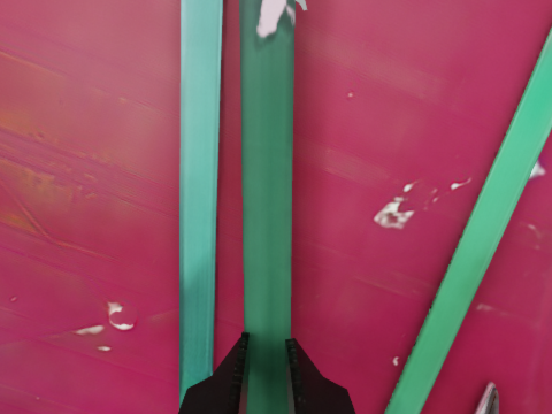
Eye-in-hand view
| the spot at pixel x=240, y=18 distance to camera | 3.5 inches |
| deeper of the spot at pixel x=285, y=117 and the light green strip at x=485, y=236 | the light green strip at x=485, y=236 |
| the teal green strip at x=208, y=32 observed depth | 4.5 inches |
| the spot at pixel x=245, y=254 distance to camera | 3.9 inches |
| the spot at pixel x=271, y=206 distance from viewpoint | 3.8 inches |
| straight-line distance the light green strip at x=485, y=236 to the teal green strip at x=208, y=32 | 5.7 inches |
